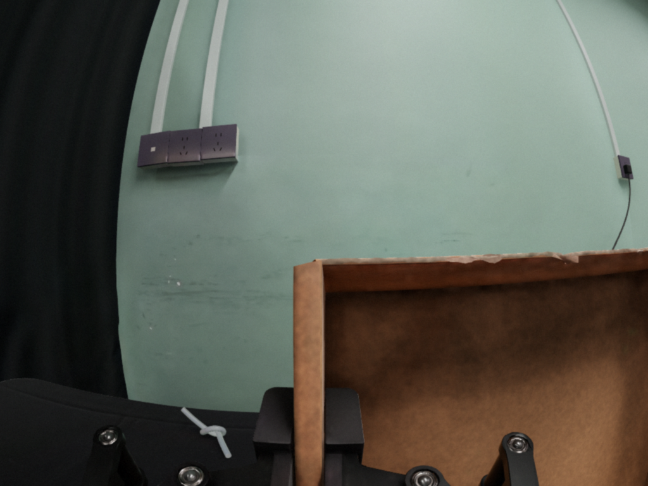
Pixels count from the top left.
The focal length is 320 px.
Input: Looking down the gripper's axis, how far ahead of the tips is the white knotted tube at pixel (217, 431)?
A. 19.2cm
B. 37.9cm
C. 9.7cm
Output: A. 19.2cm
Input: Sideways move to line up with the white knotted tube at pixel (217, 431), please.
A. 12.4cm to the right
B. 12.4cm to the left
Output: B. 12.4cm to the left
